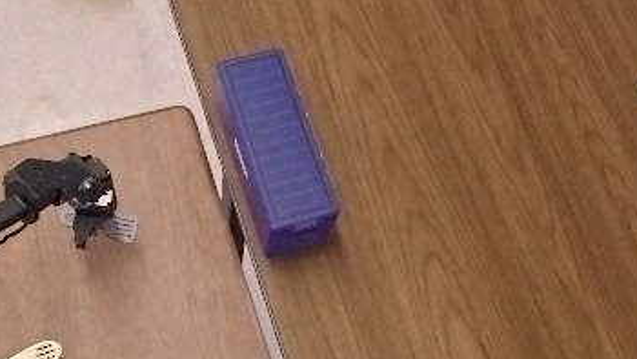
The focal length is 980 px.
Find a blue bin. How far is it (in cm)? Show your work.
Position in the image: (261, 117)
Opposite edges: (244, 56), (307, 247)
Apparent span = sqrt((307 - 244)**2 + (247 - 56)**2) = 201 px
Actual span ~ 25.4 cm
Depth = focal length * actual span / apparent span = 980 * 25.4 / 201 = 123.8 cm
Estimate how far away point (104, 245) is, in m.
1.33
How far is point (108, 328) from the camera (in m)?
1.29
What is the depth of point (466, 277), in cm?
129.3
